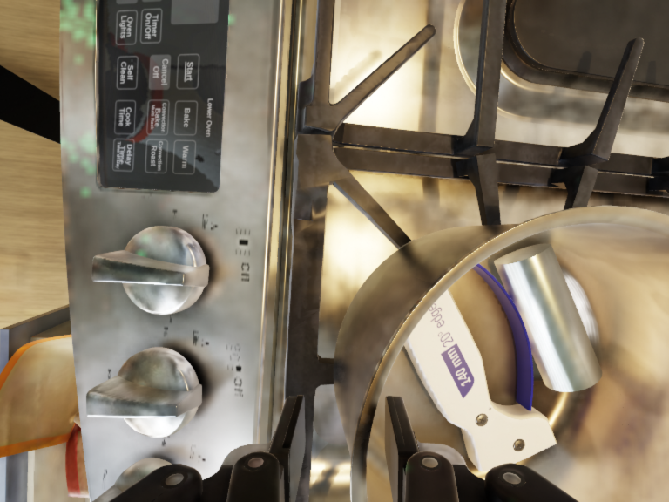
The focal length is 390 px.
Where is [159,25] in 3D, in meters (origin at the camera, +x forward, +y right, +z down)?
(0.239, -0.105, -0.136)

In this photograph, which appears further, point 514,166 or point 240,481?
point 514,166

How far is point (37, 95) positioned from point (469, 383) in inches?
26.74

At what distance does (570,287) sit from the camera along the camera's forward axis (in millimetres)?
226

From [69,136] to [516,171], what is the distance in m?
0.291

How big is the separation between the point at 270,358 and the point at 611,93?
27.2 cm

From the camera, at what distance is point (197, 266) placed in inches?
8.62

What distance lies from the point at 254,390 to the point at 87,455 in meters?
0.127

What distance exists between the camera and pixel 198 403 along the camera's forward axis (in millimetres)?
227

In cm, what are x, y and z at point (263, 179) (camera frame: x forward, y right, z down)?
(22.3, -4.0, -4.1)

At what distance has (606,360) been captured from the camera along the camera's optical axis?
0.220 m

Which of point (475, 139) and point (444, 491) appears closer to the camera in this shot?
point (444, 491)

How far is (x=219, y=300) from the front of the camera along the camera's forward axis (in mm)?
232

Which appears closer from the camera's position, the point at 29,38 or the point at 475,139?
the point at 475,139

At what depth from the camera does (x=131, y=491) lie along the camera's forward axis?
9.1 centimetres

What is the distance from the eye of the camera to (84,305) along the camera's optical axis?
253mm

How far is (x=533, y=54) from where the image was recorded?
0.275m
